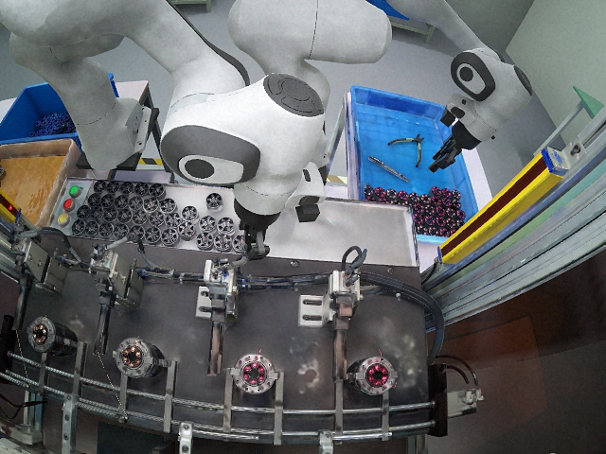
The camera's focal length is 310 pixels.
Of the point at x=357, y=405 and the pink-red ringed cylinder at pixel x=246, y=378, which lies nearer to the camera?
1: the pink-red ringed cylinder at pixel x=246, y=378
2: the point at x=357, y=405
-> 1: the pink-red ringed cylinder at pixel x=246, y=378
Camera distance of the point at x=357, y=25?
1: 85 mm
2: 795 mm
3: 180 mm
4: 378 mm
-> 4: 378 mm
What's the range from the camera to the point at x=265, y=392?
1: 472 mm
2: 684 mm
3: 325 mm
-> 1: 472 mm
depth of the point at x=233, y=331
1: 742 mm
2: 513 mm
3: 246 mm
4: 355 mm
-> 2: 513 mm
